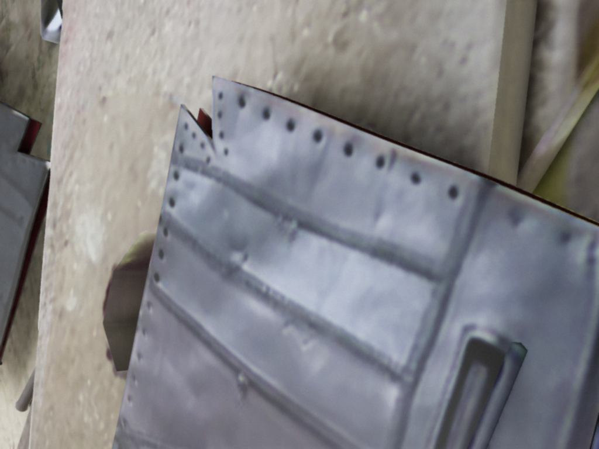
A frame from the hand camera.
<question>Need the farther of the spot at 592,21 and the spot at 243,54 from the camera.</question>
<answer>My answer is the spot at 243,54.</answer>
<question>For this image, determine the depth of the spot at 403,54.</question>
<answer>19.6 cm.</answer>
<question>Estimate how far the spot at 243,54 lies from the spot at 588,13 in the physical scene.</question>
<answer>That's roughly 11.8 cm.</answer>
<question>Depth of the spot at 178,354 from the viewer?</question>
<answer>22.7 cm.</answer>
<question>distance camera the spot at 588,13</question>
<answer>It's about 18.1 cm away.</answer>
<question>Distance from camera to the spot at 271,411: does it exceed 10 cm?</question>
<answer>Yes</answer>
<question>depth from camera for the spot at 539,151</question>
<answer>Approximately 18.9 cm.</answer>
